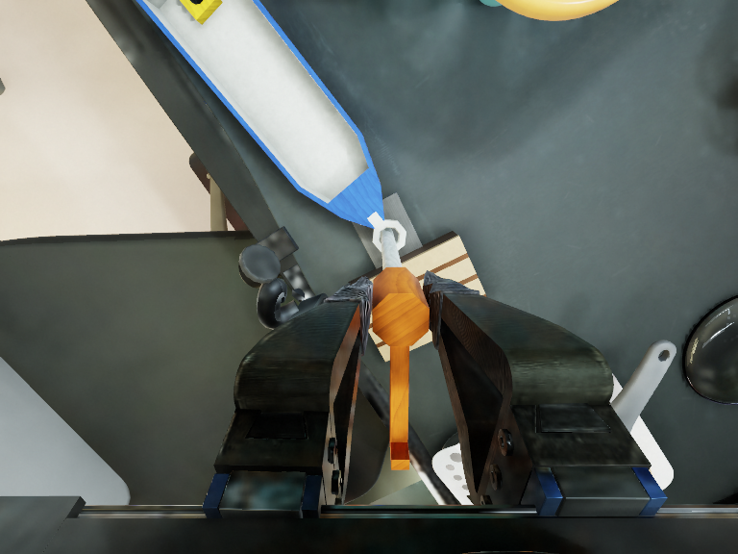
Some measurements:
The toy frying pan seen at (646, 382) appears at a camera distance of 10.4 in.
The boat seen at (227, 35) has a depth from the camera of 10.3 in.
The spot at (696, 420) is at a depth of 13.9 in.
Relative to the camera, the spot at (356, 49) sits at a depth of 10.5 in.
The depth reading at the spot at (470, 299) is 4.3 in.
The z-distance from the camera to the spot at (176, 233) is 22.2 in.
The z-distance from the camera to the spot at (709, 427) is 14.0 in.
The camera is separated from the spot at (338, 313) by 4.1 in.
